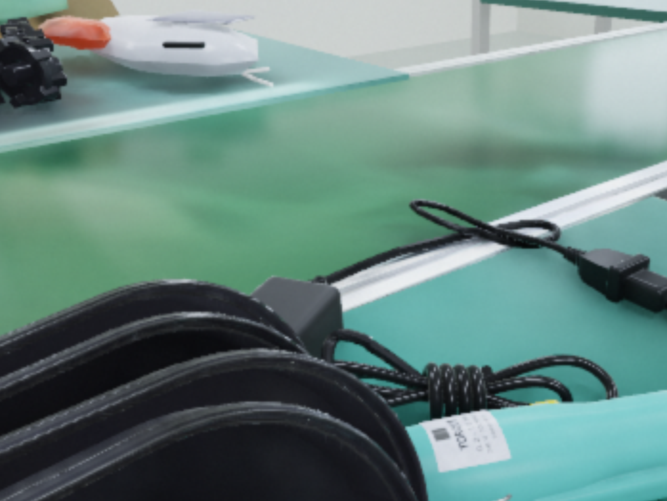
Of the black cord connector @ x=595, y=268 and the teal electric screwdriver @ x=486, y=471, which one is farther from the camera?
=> the black cord connector
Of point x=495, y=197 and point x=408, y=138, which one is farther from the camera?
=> point x=408, y=138
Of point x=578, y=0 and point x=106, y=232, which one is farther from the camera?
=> point x=578, y=0
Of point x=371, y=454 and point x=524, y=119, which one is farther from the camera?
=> point x=524, y=119
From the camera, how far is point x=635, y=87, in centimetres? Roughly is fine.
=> 90 centimeters
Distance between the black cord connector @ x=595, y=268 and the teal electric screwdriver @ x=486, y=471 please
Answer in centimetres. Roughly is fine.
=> 21 centimeters
